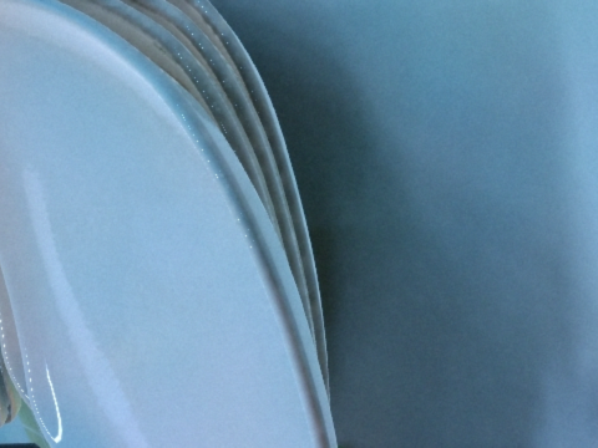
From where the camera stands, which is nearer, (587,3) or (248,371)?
(587,3)

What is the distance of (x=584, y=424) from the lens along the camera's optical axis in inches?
6.70

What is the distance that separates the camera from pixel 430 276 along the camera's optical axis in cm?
19.1

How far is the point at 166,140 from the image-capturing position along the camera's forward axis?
0.174 metres

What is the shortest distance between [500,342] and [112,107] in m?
0.126

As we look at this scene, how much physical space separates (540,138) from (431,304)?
2.47 inches

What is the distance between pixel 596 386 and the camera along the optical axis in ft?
0.537

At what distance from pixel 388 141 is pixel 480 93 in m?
0.033

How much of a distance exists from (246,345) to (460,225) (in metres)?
0.065

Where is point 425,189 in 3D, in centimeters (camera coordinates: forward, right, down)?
(18.2, 3.4, -0.9)

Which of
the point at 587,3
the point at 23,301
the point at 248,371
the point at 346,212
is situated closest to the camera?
the point at 587,3

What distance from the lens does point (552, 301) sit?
0.540 ft

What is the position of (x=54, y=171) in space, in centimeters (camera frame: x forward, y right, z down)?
(26.0, -9.1, -2.0)

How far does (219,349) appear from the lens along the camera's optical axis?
196mm

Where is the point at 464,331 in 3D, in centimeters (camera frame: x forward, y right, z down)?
(18.9, 4.6, 3.0)

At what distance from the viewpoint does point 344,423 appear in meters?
0.248

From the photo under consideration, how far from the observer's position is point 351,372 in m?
0.234

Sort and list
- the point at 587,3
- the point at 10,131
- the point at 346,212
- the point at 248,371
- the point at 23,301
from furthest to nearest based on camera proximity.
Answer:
the point at 23,301
the point at 10,131
the point at 346,212
the point at 248,371
the point at 587,3

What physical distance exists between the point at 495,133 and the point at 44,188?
0.621 ft

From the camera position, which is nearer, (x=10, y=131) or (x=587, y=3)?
(x=587, y=3)

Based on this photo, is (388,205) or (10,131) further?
(10,131)

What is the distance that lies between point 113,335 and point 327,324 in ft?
0.301

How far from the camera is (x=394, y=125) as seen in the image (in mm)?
182
